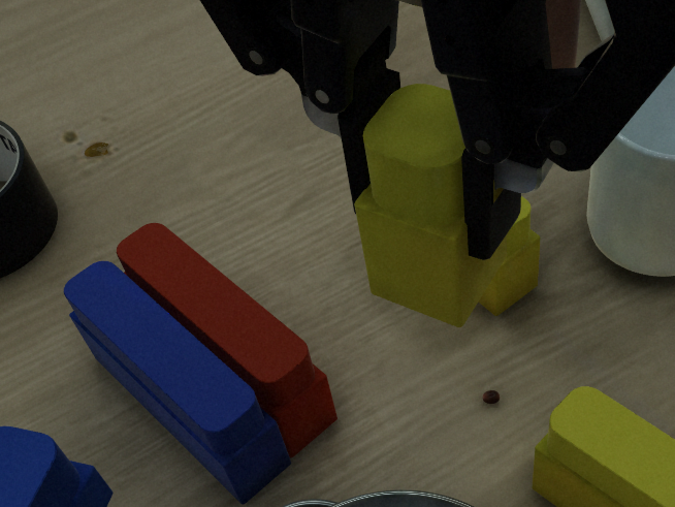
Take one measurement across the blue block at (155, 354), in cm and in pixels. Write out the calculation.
Physical size: about 13.7 cm
Opposite edges: (76, 275), (276, 476)
Size in pixels = sqrt((276 - 76)^2 + (476 - 275)^2) = 284 px
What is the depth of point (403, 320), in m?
0.493
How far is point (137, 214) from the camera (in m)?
0.554
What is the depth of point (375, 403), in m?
0.466
